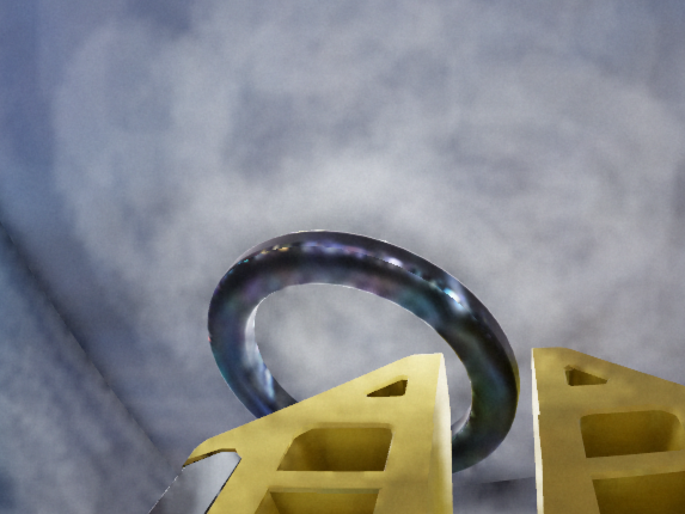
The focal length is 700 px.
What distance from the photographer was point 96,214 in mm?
117

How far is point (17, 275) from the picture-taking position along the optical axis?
12.5 centimetres

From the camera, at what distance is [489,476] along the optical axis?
14.7 centimetres

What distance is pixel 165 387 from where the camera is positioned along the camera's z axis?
0.143 metres

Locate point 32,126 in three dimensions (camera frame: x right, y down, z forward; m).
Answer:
(-0.052, -0.020, 0.108)

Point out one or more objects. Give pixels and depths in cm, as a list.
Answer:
- black ring [347,267]: 8.7 cm

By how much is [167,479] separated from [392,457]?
109 millimetres

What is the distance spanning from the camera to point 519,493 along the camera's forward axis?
0.144 m

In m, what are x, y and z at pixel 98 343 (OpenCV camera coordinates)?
(-0.050, 0.018, 0.138)

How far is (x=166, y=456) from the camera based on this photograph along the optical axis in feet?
0.525

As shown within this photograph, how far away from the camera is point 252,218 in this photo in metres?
0.112

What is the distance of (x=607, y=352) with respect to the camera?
11.9 cm
